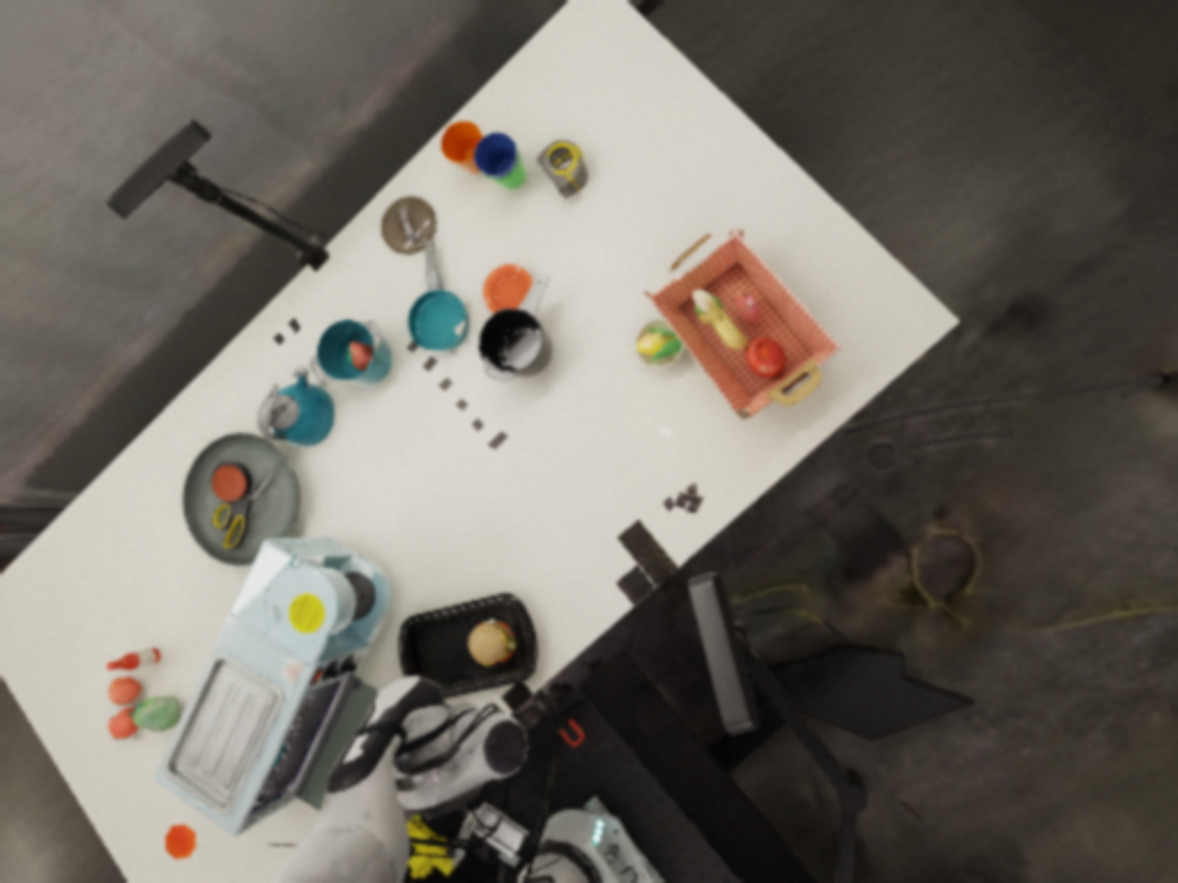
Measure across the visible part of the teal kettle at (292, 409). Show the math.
True span ≈ 14.5 cm
Opposite edges: (271, 386), (321, 442)
Span in the image = √((321 − 271)² + (442 − 386)²) = 75 px
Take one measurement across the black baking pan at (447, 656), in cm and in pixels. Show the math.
True span ≈ 25.8 cm
Opposite edges: (400, 665), (535, 631)
Span in the image = √((535 − 400)² + (665 − 631)²) = 139 px
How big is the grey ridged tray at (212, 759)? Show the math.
True span ≈ 23.1 cm
Opposite edges: (193, 795), (252, 669)
Span in the image = √((252 − 193)² + (795 − 669)²) = 139 px
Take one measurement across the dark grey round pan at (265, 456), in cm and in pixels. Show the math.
True span ≈ 24.5 cm
Opposite edges: (191, 533), (289, 460)
Span in the image = √((289 − 191)² + (533 − 460)²) = 122 px
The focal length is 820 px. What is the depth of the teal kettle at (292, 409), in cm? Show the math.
Distance from the camera = focal length × true span / span in the image = 820 × 14.5 / 75 = 158.5 cm
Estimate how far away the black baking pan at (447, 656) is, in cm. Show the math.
Distance from the camera = focal length × true span / span in the image = 820 × 25.8 / 139 = 152.2 cm
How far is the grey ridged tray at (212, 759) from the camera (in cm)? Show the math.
Distance from the camera = focal length × true span / span in the image = 820 × 23.1 / 139 = 136.3 cm
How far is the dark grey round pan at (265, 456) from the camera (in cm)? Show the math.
Distance from the camera = focal length × true span / span in the image = 820 × 24.5 / 122 = 164.7 cm
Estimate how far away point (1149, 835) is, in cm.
185.6
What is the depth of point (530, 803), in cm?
140.0
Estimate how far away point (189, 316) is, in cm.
191.7
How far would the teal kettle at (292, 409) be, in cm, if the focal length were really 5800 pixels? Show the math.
Distance from the camera = focal length × true span / span in the image = 5800 × 14.5 / 75 = 1121.3 cm
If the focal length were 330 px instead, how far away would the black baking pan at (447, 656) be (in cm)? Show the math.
Distance from the camera = focal length × true span / span in the image = 330 × 25.8 / 139 = 61.3 cm
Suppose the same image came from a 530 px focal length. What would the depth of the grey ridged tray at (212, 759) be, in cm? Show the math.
Distance from the camera = focal length × true span / span in the image = 530 × 23.1 / 139 = 88.1 cm
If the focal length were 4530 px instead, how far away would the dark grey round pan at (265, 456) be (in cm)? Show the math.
Distance from the camera = focal length × true span / span in the image = 4530 × 24.5 / 122 = 909.7 cm
